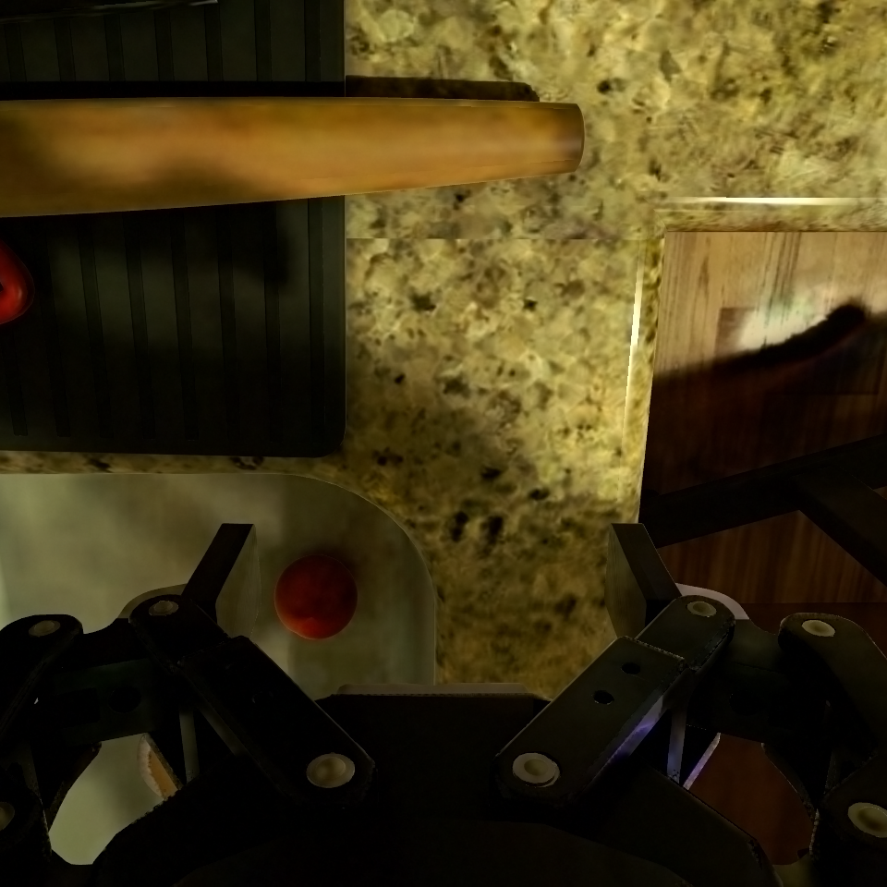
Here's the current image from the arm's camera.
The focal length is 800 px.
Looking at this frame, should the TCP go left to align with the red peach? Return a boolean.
True
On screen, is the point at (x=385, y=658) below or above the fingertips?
Below
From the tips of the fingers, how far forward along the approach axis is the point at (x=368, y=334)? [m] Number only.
0.17
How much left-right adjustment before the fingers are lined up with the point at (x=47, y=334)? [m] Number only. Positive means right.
-0.17
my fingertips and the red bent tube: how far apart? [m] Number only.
0.23
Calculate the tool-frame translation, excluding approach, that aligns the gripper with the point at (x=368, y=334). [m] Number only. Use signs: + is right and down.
[-0.03, -0.02]
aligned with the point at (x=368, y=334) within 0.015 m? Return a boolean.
False
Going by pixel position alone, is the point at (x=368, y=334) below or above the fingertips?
Above
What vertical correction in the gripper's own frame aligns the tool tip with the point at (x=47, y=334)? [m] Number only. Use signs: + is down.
-0.02
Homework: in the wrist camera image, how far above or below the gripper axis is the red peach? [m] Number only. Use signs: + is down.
+0.22
